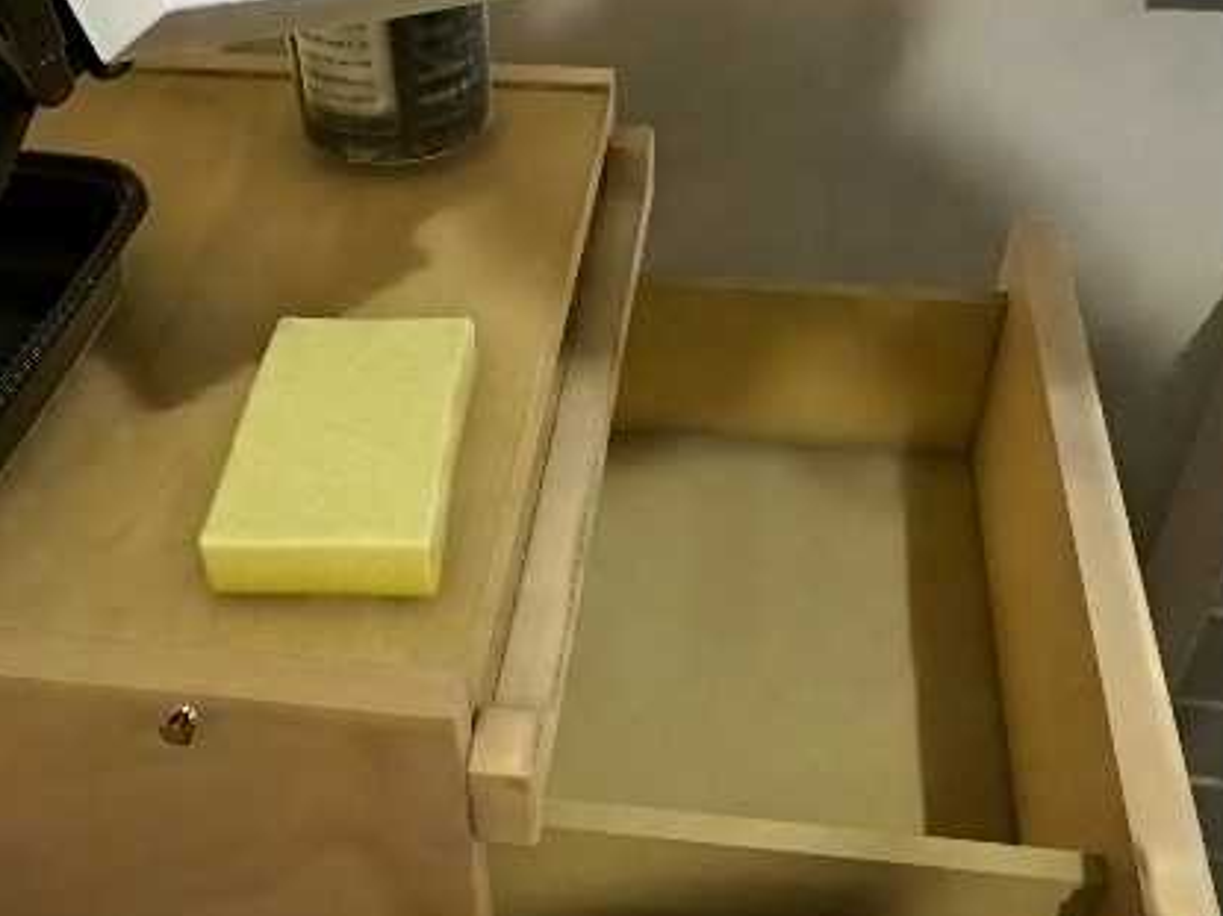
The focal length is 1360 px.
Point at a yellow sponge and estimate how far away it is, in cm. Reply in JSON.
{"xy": [352, 416], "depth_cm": 42.4}
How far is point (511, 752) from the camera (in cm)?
38.5
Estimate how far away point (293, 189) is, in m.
0.574
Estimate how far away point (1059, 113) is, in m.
0.708
